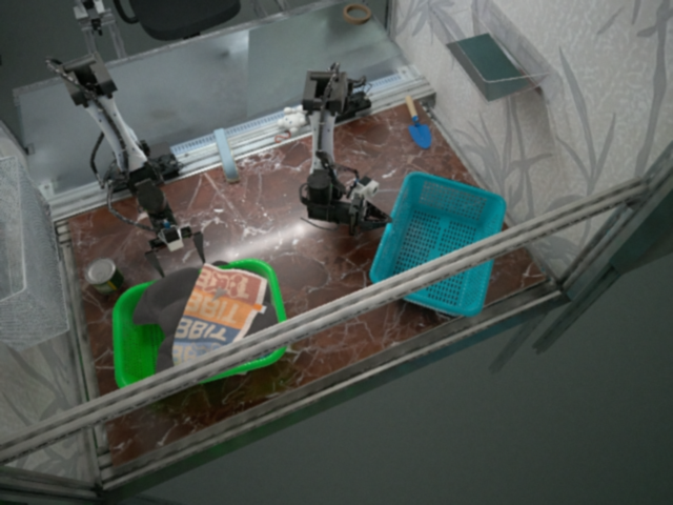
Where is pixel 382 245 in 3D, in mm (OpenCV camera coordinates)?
(108, -16, 1173)

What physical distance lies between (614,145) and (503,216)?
0.302m

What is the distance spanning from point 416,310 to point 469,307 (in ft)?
0.425

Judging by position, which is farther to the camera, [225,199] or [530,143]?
[225,199]

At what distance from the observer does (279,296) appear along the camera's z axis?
1.133m

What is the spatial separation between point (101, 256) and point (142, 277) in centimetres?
13.8

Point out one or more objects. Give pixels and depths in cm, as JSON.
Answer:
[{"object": "towel", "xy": [223, 320], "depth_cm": 110.8}, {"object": "blue toy shovel", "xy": [423, 130], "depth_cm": 150.1}, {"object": "white plush toy", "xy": [293, 123], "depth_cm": 149.2}, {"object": "green cylindrical container", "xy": [102, 271], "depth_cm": 122.7}, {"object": "teal plastic basket", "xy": [488, 211], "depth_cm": 128.6}]

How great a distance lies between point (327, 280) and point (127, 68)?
1.060 m

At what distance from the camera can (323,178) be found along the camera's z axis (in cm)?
116.2

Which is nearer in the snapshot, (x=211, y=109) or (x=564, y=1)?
(x=564, y=1)

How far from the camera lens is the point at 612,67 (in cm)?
92.0

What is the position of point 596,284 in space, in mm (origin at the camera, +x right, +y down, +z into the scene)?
(763, 94, 1458)

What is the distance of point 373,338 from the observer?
1181mm

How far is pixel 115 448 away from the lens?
3.516 ft

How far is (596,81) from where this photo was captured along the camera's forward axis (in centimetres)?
96.7

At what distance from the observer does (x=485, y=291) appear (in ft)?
3.667

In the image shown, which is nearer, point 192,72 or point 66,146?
point 66,146

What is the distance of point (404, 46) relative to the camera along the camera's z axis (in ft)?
5.498
